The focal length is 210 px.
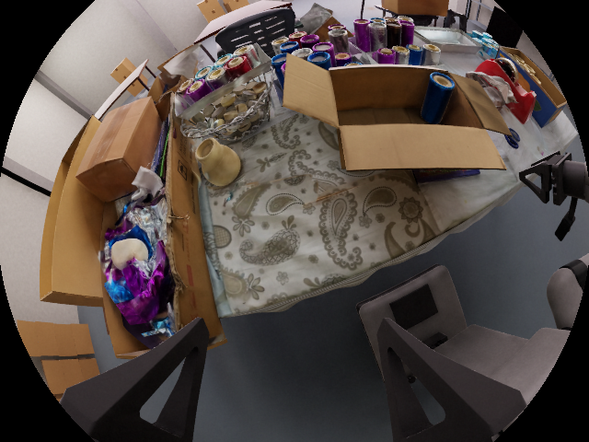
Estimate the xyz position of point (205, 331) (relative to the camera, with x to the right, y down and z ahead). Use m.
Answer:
(-0.045, 0.056, 0.088)

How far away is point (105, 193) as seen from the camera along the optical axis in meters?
0.361

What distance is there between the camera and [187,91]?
0.363 m

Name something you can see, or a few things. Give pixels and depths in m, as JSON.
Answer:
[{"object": "closed cardboard box", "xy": [129, 140], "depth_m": 0.322}, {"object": "open cardboard packing box", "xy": [383, 129], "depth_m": 0.241}, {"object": "cream rounded disc", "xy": [118, 256], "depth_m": 0.316}, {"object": "silver candle", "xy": [432, 52], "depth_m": 0.327}, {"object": "foil scraps", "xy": [112, 273], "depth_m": 0.317}]

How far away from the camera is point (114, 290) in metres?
0.303

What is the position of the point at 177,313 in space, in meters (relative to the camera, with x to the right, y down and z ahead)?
(-0.167, 0.132, 0.239)

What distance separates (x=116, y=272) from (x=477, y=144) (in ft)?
2.273

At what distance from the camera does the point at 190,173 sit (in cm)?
41.6

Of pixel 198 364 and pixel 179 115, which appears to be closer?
pixel 198 364

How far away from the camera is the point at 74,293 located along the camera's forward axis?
223mm

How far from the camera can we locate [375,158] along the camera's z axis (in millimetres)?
227

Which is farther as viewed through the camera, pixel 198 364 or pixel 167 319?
pixel 167 319

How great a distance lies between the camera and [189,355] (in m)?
0.074

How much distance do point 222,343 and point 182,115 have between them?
0.493 m

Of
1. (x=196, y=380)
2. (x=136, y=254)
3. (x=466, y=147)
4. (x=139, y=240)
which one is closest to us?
(x=196, y=380)

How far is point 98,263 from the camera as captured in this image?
1.045 feet

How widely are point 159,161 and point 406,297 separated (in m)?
0.988

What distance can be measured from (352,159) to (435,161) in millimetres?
109
